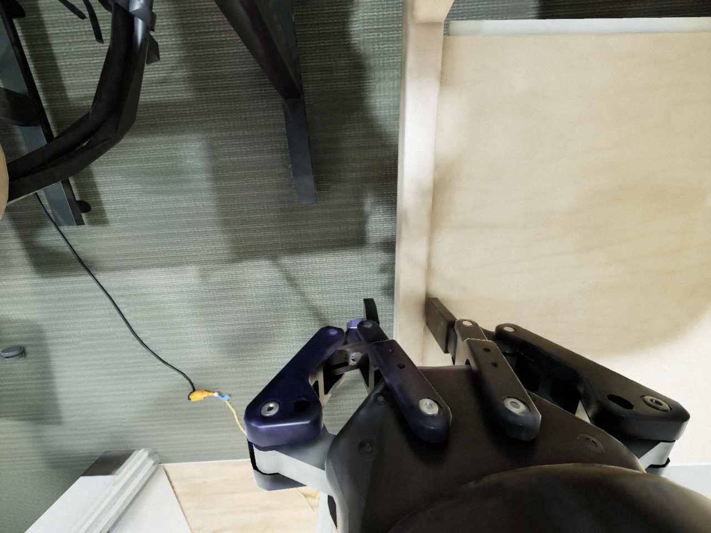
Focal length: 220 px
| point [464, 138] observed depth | 13.6 centimeters. |
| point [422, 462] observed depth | 5.7 centimeters. |
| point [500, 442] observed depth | 6.2 centimeters. |
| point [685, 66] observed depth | 12.8 centimeters. |
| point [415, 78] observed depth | 12.5 centimeters. |
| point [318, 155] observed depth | 76.5 centimeters. |
